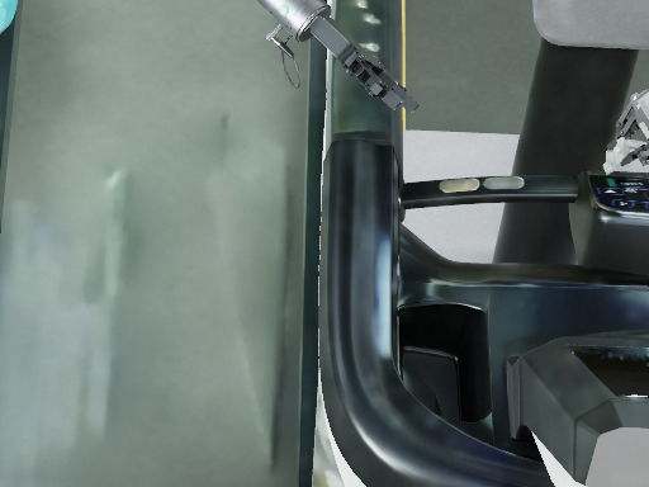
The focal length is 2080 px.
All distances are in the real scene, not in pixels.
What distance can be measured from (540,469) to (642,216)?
347 mm

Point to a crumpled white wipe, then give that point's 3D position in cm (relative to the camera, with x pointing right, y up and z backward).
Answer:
(623, 143), at (34.4, 11.5, -239.2)

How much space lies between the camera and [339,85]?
259.1cm

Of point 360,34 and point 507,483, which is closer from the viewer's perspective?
point 507,483

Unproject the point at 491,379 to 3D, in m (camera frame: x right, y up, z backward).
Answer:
(0.189, -0.155, -2.359)

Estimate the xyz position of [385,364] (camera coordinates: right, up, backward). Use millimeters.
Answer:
(70, -137, -2358)

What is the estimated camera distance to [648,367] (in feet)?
6.763

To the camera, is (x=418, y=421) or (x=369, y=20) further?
(x=369, y=20)

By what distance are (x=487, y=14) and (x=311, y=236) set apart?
1.920 ft

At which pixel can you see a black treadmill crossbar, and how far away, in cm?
[548, 189], 254.0 cm

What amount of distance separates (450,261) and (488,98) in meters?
1.227

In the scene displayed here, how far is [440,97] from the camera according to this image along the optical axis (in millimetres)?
3728

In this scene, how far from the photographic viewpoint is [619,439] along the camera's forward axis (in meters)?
1.840

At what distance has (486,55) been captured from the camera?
3790mm

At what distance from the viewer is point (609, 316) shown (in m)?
2.377

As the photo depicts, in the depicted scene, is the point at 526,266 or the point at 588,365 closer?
the point at 588,365

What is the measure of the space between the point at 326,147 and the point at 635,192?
387mm

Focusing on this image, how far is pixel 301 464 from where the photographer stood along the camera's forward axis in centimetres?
333.0

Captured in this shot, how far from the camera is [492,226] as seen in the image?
3248 mm
